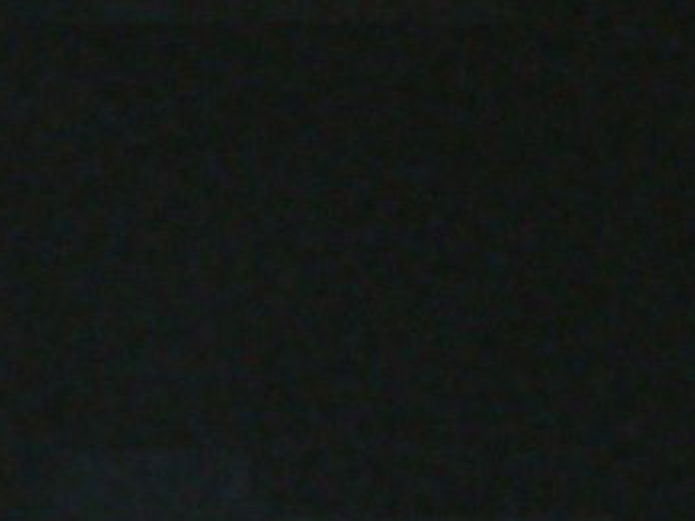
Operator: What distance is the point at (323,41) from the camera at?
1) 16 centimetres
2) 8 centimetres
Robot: 2
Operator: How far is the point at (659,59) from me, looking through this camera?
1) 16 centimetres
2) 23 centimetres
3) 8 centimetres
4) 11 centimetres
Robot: 3
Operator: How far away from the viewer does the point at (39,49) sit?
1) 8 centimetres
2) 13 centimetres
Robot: 1
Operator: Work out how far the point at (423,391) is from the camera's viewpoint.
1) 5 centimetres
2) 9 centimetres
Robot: 2
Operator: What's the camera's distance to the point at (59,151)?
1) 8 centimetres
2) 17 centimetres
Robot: 1
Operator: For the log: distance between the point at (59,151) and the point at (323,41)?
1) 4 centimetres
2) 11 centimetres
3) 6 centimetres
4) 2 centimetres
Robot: 4
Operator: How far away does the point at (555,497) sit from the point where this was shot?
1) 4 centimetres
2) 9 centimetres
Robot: 2
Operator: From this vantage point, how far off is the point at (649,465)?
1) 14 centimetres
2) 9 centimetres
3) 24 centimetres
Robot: 2
